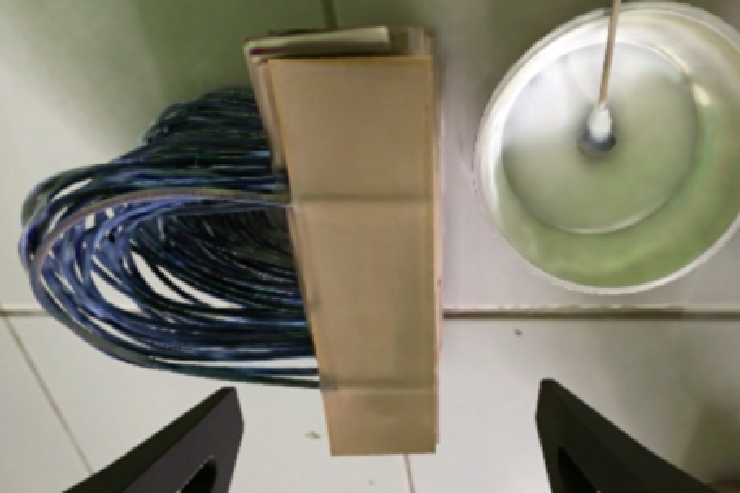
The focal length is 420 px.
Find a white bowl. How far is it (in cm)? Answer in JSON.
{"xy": [664, 130], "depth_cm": 18.3}
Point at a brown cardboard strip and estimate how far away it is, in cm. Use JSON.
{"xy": [332, 114], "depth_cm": 12.0}
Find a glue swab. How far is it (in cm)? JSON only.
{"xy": [592, 143], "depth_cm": 18.2}
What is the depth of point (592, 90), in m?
0.182
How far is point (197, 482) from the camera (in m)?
0.088
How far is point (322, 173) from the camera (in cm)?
12.9
